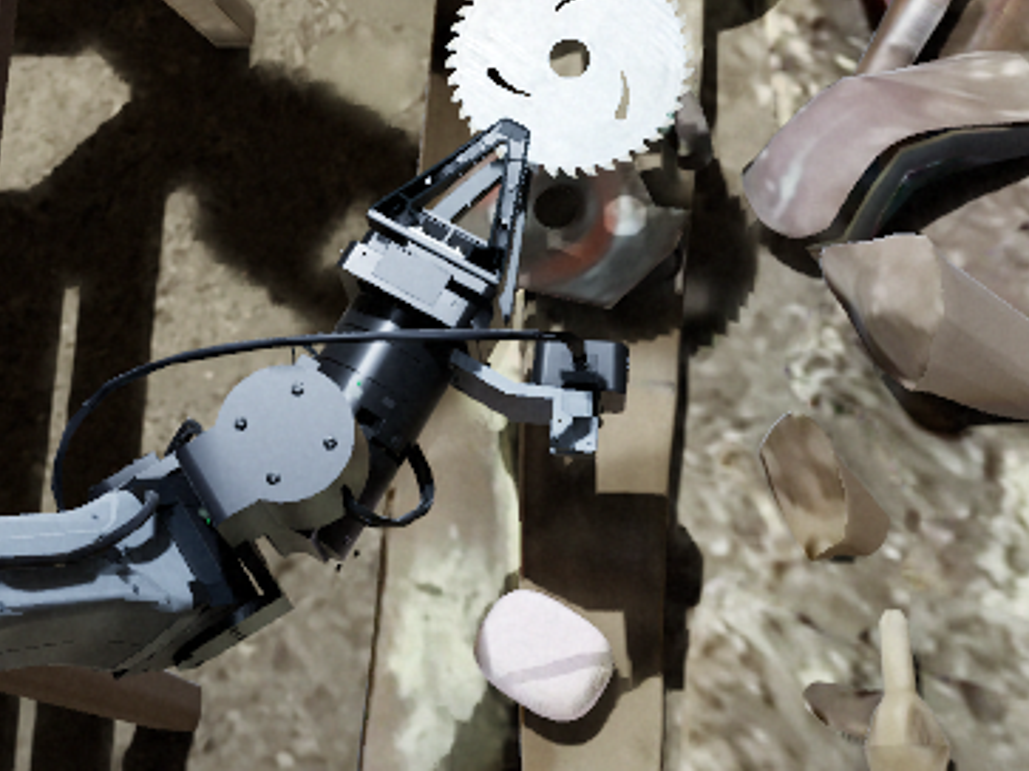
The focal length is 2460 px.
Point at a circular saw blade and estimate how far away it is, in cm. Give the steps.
Location: (579, 111)
Opposite edges: (465, 101), (685, 22)
Apparent size = sqrt((685 - 465)^2 + (101 - 22)^2) = 234 px
Physical size: about 10.8 cm
Distance from the camera = focal length * physical size / apparent size = 2460 * 10.8 / 234 = 113.5 cm
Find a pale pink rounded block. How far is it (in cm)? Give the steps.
Location: (571, 659)
Opposite edges: (485, 619), (601, 691)
Apparent size = sqrt((601 - 485)^2 + (691 - 619)^2) = 137 px
Physical size: about 6.4 cm
Distance from the camera = focal length * physical size / apparent size = 2460 * 6.4 / 137 = 114.9 cm
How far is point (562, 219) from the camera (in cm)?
123.8
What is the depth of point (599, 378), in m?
1.078
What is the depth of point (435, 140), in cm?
143.4
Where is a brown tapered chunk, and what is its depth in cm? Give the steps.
Location: (922, 338)
Opposite edges: (916, 390), (992, 294)
Apparent size = sqrt((992 - 916)^2 + (390 - 294)^2) = 122 px
Physical size: about 5.9 cm
Distance from the camera = focal length * physical size / apparent size = 2460 * 5.9 / 122 = 119.0 cm
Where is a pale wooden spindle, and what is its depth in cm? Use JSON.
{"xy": [911, 721], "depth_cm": 114.1}
